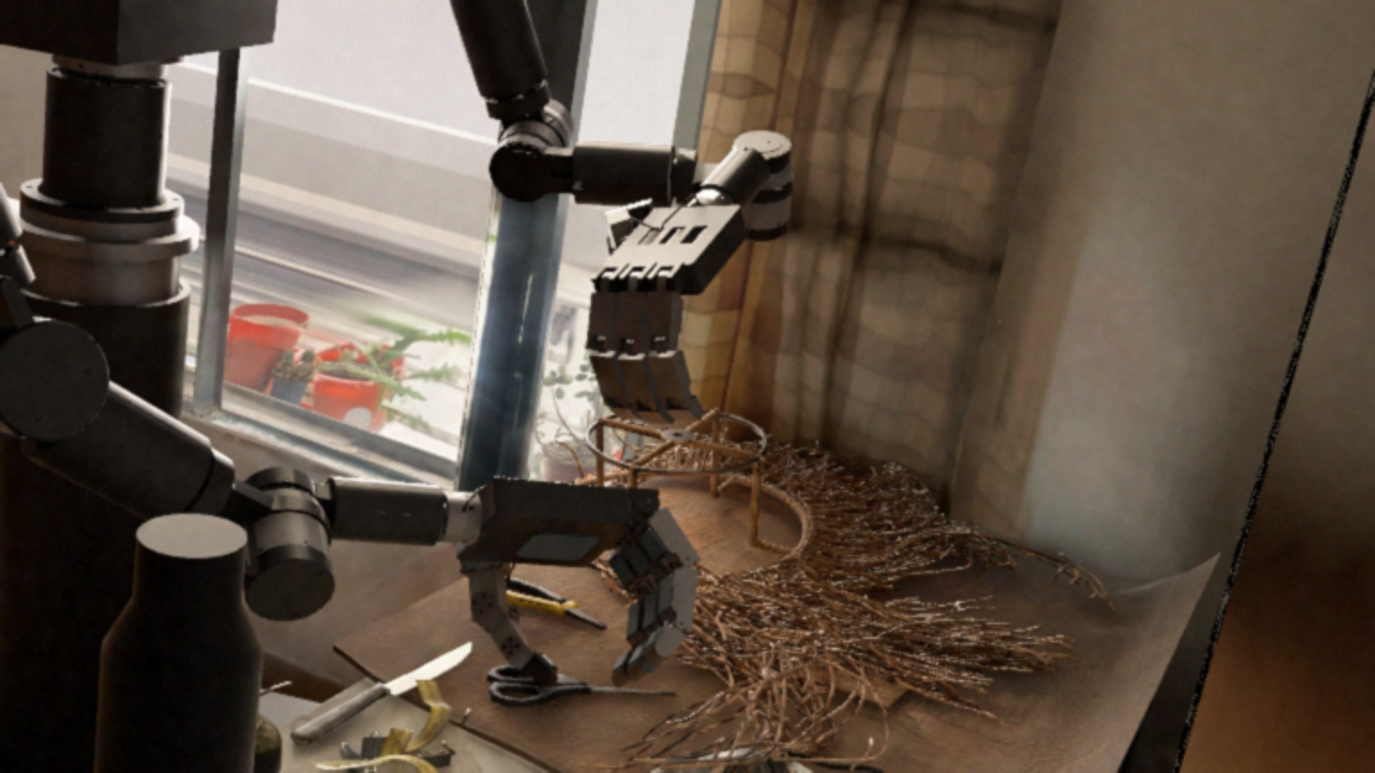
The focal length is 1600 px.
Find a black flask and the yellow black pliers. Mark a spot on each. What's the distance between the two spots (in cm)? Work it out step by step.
Black flask: pixel (179, 668), depth ≈ 87.5 cm
Yellow black pliers: pixel (539, 600), depth ≈ 151.2 cm
Gap across the image ≈ 14.6 cm
Depth gap = 151.2 − 87.5 = 63.7 cm
Total distance = √(gap across the image² + depth gap²) = √(14.6² + 63.7²) = 65.4 cm
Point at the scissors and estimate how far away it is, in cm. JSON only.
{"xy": [500, 682], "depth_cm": 135.9}
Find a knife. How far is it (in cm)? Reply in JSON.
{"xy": [401, 684], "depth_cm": 133.3}
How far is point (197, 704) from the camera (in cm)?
88.1
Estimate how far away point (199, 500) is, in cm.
114.2
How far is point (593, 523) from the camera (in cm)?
131.6
